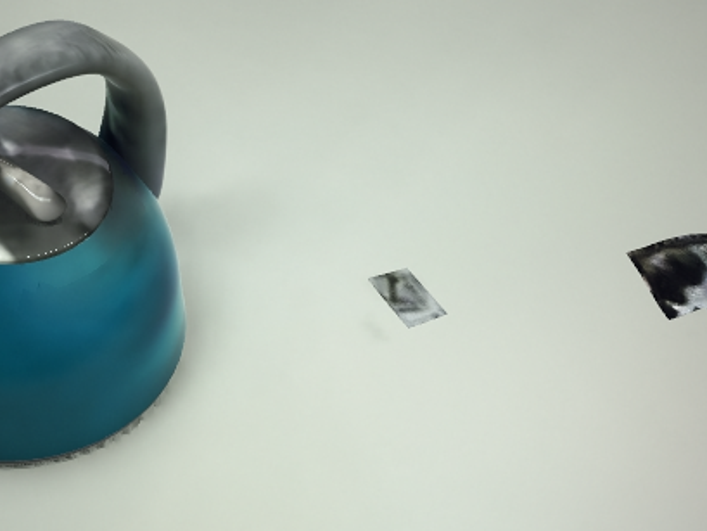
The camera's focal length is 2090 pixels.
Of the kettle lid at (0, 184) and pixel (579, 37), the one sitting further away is pixel (579, 37).
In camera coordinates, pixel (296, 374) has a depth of 73.9 cm.
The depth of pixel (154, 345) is 70.5 cm.
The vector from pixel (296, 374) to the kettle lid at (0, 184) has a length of 13.2 cm.
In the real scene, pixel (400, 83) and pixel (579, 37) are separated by 8.6 cm, point to point.
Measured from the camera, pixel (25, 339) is 66.9 cm away.
